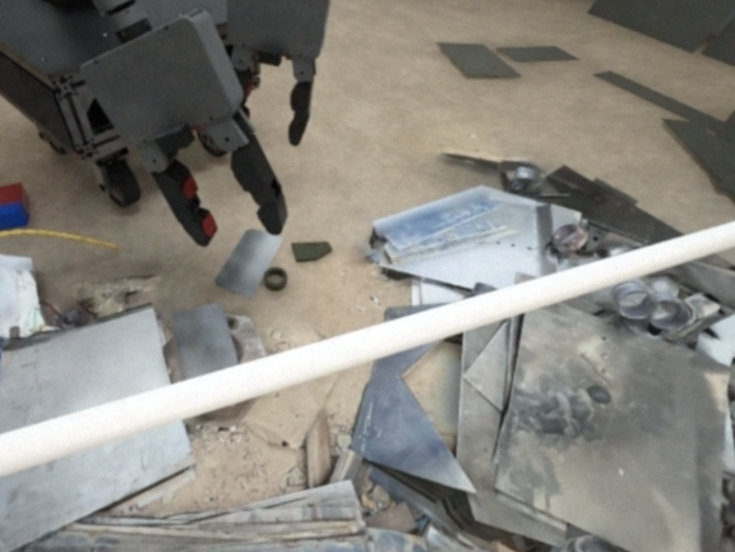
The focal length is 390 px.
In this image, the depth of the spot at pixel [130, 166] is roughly 81 cm.
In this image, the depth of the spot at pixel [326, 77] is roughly 154 cm.
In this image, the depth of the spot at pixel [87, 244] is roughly 78 cm.
